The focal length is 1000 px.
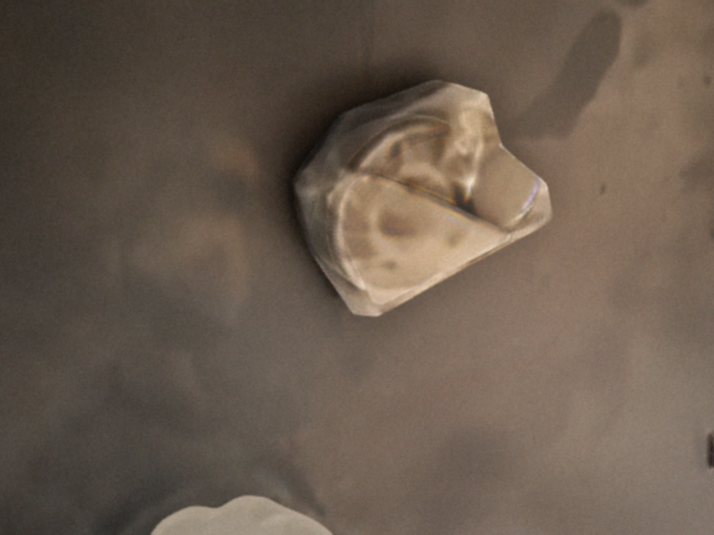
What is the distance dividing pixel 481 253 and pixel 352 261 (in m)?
0.038

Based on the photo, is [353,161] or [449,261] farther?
[449,261]

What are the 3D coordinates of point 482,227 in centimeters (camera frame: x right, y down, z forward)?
(3.2, -1.0, 25.4)

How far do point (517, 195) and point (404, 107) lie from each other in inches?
1.76

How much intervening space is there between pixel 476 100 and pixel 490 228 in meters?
0.033

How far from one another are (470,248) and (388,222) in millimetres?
28

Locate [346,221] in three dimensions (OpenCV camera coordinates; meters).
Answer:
(-0.002, -0.011, 0.233)

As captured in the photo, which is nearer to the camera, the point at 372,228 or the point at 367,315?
the point at 372,228

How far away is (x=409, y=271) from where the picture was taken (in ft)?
0.819

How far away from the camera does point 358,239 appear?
0.777 ft

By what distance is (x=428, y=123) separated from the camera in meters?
0.237

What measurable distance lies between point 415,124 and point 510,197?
0.041 m

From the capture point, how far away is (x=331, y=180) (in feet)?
0.763

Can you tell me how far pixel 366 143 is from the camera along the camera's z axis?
23.1 centimetres

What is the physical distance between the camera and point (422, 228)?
0.799 feet

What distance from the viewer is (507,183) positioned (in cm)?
26.0

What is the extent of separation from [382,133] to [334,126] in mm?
14

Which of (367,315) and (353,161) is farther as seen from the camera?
(367,315)

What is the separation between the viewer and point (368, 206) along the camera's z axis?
234 millimetres

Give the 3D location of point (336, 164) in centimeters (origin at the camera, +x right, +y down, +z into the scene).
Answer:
(-0.5, -2.4, 23.3)

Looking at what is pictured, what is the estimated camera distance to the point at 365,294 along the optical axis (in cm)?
25.6
